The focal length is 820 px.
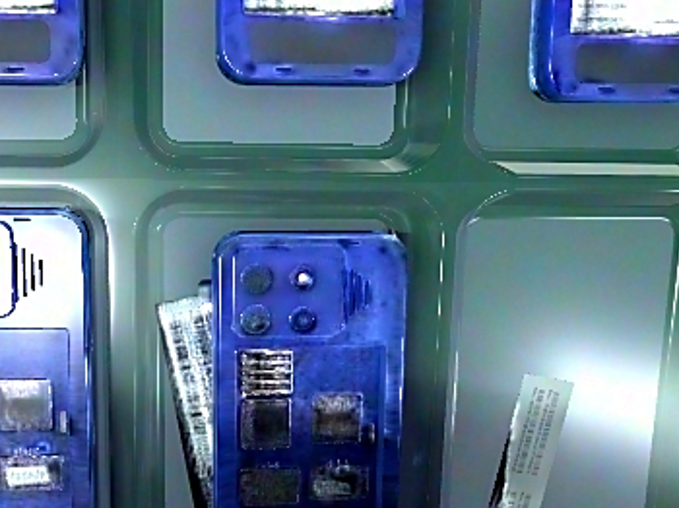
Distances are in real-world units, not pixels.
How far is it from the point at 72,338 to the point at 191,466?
0.056 metres

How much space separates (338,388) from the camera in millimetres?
239

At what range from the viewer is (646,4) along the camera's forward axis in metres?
0.251

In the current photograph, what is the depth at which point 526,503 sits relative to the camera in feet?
0.873

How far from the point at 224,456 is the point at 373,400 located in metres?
0.047

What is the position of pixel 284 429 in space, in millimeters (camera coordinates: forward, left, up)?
(235, 16, -51)

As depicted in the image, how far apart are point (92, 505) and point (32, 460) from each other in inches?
0.84

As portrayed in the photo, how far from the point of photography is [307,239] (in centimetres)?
22.8

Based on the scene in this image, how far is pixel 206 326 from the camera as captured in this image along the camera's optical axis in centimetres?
23.7

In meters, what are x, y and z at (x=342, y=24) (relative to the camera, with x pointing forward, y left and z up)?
(0.225, 0.000, 0.060)

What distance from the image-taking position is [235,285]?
22.2 centimetres

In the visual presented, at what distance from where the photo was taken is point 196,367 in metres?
0.237

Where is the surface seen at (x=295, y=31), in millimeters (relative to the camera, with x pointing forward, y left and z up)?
(222, 12, 57)

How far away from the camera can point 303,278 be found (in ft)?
0.741

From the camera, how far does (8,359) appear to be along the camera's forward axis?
0.709 feet
